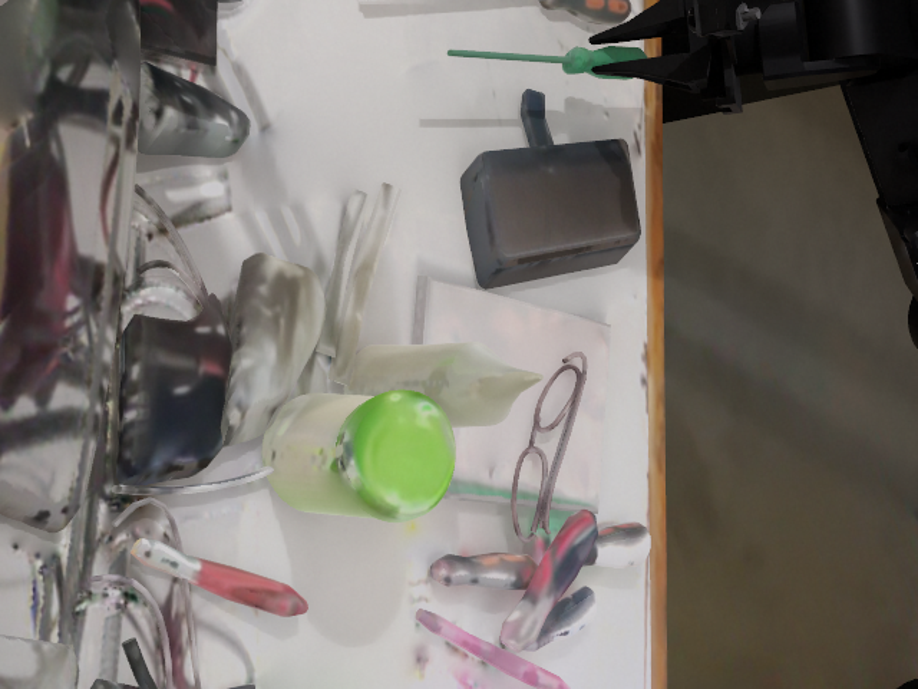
(1) Looking at the picture, what's the actual width of the jar at (x=327, y=450)? Answer in a sentence.
Solution: The jar at (x=327, y=450) has a width of 8 cm.
(2) longest dimension the jar at (x=327, y=450)
Answer in a sentence.
Solution: Measured along its longest side, the jar at (x=327, y=450) is about 12 cm.
(3) Is it the dark grey box at (x=593, y=197) or the white squeeze bottle at (x=443, y=369) that's closer to the camera? Answer in a sentence.
Solution: Comparing the dark grey box at (x=593, y=197) and the white squeeze bottle at (x=443, y=369), the smaller distance from the camera belongs to the white squeeze bottle.
(4) I need to know which of the jar at (x=327, y=450) and the green screwdriver at (x=584, y=61) is farther from the camera. Answer in a sentence.
Solution: Of the jar at (x=327, y=450) and the green screwdriver at (x=584, y=61), the one sitting further away is the green screwdriver.
